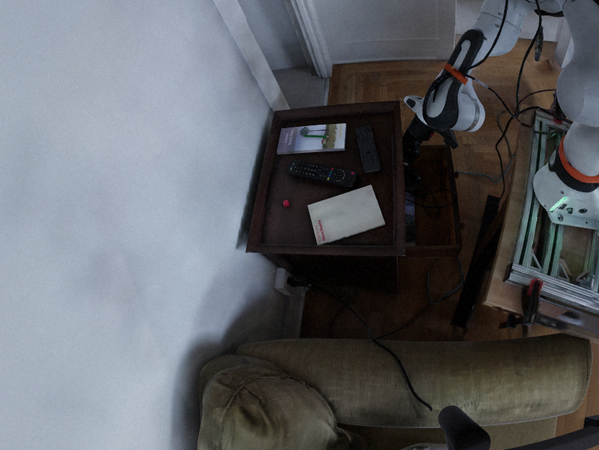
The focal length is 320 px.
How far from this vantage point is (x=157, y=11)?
53.0 cm

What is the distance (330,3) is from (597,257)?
1.817 metres

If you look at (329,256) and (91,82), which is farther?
(329,256)

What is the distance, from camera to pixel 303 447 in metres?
0.563

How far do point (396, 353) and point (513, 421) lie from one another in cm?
33.4

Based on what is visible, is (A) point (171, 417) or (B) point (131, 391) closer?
(B) point (131, 391)

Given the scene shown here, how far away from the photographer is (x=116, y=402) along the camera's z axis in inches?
18.31

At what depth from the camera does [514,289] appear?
605 mm

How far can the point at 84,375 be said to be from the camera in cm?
40.9

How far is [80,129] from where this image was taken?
1.356ft

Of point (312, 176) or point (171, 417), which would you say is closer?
point (171, 417)

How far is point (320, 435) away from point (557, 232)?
0.698 m

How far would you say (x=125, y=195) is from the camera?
0.521 meters

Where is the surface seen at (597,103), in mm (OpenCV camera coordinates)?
(439, -174, 303)

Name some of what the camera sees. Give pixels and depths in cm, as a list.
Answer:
- black remote (349, 177): 87.9 cm
- white book (325, 214): 87.5 cm
- lavender book (294, 141): 100.0 cm

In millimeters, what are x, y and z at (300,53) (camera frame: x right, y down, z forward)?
(-2, -1173, 1992)

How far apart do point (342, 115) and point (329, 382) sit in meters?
0.786

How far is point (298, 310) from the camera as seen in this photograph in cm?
140.6
